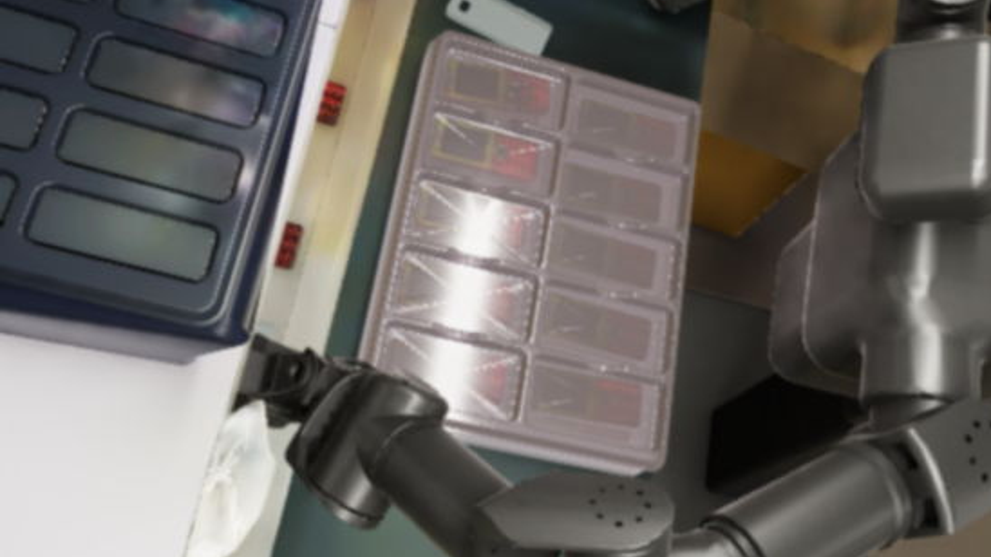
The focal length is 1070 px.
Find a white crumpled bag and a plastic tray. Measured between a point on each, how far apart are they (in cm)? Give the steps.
White crumpled bag: pixel (234, 498), depth ≈ 75.5 cm
Plastic tray: pixel (523, 170), depth ≈ 130.9 cm
Difference across the image ≈ 34.7 cm
Depth difference = 130.9 − 75.5 = 55.4 cm
Total distance = √(difference across the image² + depth difference²) = √(34.7² + 55.4²) = 65.4 cm
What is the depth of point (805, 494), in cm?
82.2
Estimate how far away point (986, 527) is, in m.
2.30
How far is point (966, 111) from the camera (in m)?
0.84
